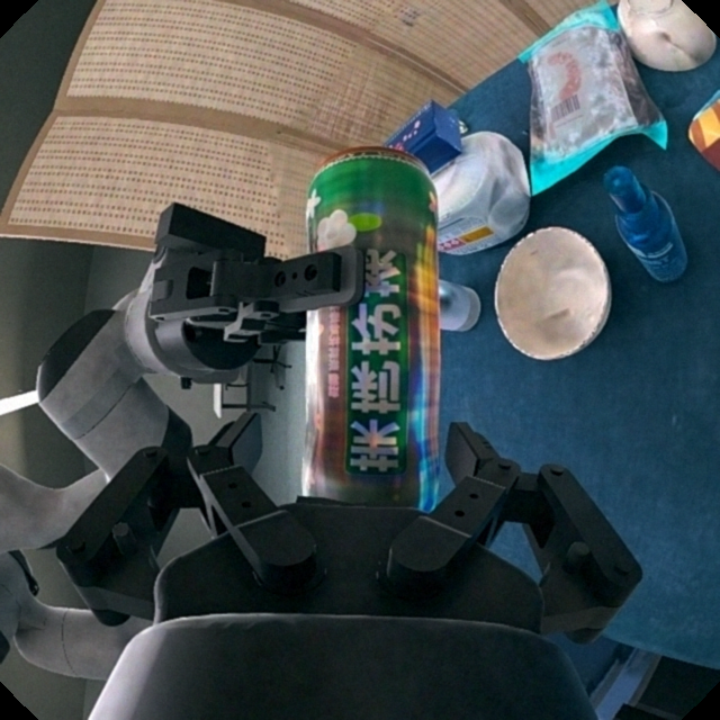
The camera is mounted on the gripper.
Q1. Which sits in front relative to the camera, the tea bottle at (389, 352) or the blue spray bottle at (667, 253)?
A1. tea bottle

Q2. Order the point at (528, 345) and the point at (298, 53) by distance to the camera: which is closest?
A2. point at (528, 345)

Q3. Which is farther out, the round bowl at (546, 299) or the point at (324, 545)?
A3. round bowl at (546, 299)

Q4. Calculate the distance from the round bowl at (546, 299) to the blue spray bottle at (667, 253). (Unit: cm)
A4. 15.4

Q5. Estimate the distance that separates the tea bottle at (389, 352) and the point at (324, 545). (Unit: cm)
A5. 7.1

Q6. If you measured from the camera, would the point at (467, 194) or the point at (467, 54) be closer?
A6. point at (467, 194)

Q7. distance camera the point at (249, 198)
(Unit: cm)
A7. 81.9

